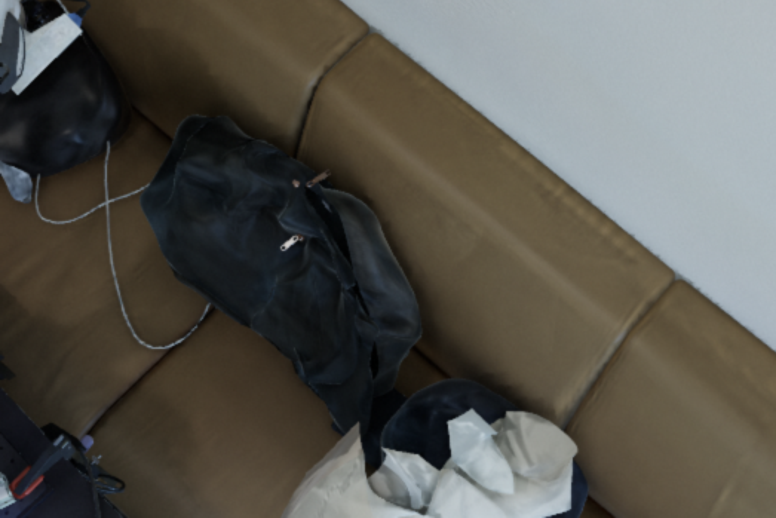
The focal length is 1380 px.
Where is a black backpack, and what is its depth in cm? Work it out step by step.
Position in the image: (212, 204)
Edge pixels: (170, 148), (402, 361)
Size in pixels = sqrt((402 - 170)^2 + (361 - 148)^2) = 315 px
Actual size ≈ 49.6 cm
Distance from the camera = focal length * actual size / size in pixels = 1380 * 49.6 / 315 = 217.3 cm
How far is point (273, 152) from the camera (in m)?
2.112
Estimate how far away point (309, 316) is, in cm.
217.0
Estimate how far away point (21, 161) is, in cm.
235.9
